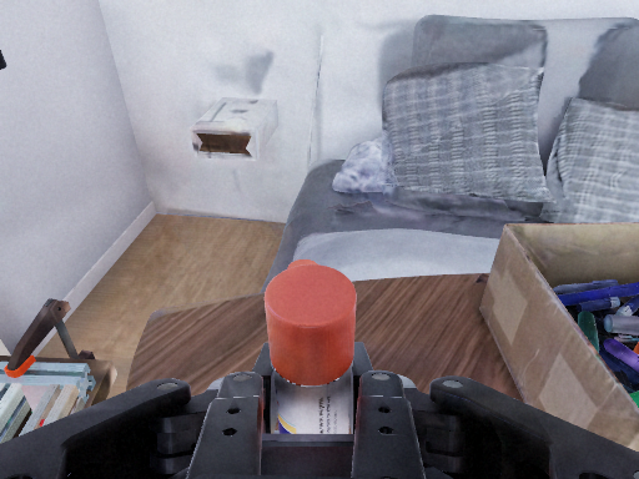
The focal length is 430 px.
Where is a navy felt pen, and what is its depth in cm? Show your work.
Location: (603, 304)
Edge pixels: (576, 308), (620, 301)
Span in pixels = √((620 − 576)² + (308 − 301)²) = 45 px
True span ≈ 4.3 cm
Distance = focal length × true span ÷ span in pixels = 430 × 4.3 ÷ 45 = 41.1 cm
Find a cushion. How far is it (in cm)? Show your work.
Location: (492, 127)
Edge pixels: (382, 124), (537, 134)
Span in pixels = √((537 − 382)² + (134 − 124)²) = 155 px
True span ≈ 48.7 cm
Distance = focal length × true span ÷ span in pixels = 430 × 48.7 ÷ 155 = 135.1 cm
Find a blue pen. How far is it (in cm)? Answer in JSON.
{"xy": [578, 298], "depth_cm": 39.9}
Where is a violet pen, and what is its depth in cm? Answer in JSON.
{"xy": [629, 359], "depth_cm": 34.4}
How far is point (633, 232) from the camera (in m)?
0.40
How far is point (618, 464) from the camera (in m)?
0.08
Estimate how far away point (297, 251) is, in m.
1.20
